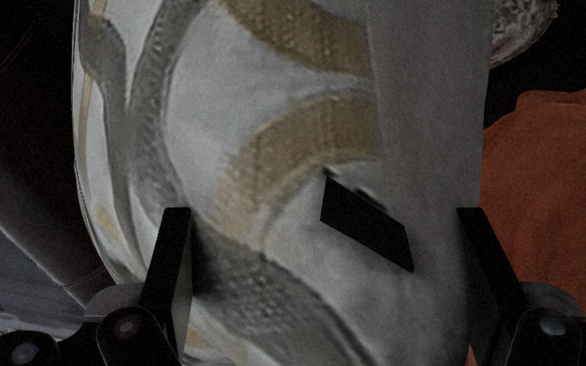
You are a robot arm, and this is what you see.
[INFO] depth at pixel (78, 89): 23.7 centimetres
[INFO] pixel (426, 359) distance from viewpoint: 11.2 centimetres
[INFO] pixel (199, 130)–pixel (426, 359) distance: 8.1 centimetres
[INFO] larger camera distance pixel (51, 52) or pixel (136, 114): Pixel (51, 52)
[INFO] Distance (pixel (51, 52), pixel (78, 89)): 62.6 centimetres
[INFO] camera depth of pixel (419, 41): 17.4 centimetres
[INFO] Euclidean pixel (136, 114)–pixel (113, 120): 1.7 centimetres
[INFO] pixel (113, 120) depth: 18.6 centimetres
